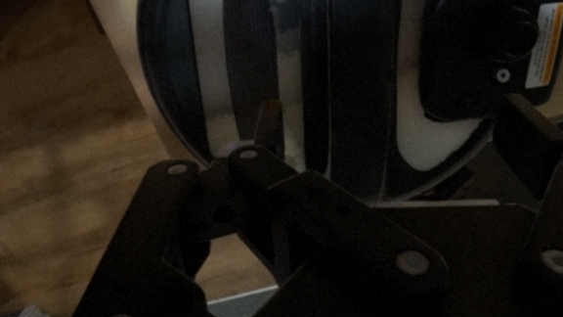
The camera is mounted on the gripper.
Compute the distance along the gripper's forward axis from the finger tips to the surface at (253, 22). Report lengths in metres.
Answer: approximately 0.093 m
Along the approach vector, what's the offset from the TCP to the surface at (537, 47)? Report lengths in metres.
Answer: approximately 0.095 m
Along the approach axis only, how far from the fingertips to the surface at (454, 148)? Report lengths in metres.
Answer: approximately 0.102 m
hand lined up w/ the surface at (454, 148) to within 0.05 m? (Y/N)
Answer: N
What lateral and vertical jog brings the TCP onto the line toward the surface at (253, 22)? Report lengths in metres.
Answer: 0.063 m to the left, then 0.015 m up
Should the TCP slide left or right to align with the surface at (537, 47)?
Answer: right
